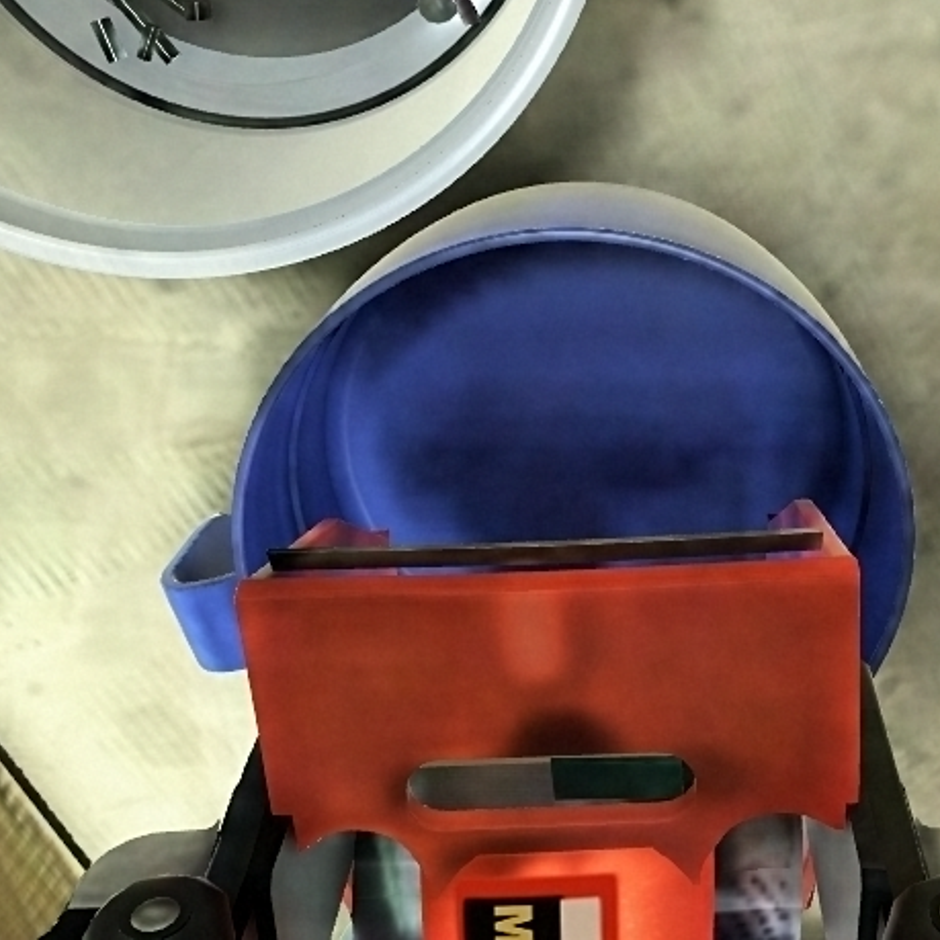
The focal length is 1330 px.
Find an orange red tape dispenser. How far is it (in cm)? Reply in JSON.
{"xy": [529, 768], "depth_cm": 15.4}
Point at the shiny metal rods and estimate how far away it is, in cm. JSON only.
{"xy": [156, 39], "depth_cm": 21.3}
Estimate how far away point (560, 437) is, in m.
0.248
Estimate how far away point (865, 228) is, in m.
0.235
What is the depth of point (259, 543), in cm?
21.5
